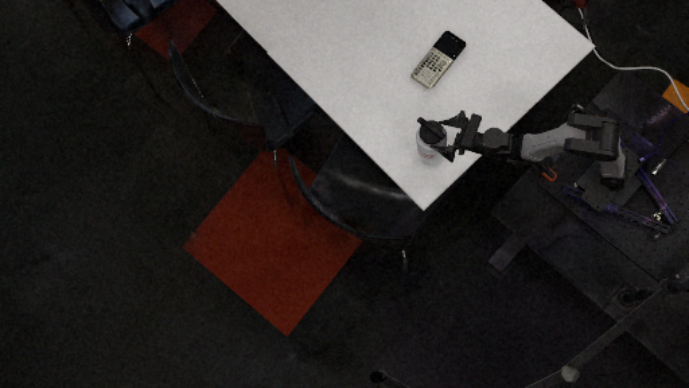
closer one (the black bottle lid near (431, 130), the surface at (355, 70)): the black bottle lid near (431, 130)
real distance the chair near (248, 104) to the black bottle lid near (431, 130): 3.0 ft
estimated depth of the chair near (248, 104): 8.5 ft
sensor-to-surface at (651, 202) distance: 6.4 ft
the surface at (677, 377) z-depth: 8.6 ft
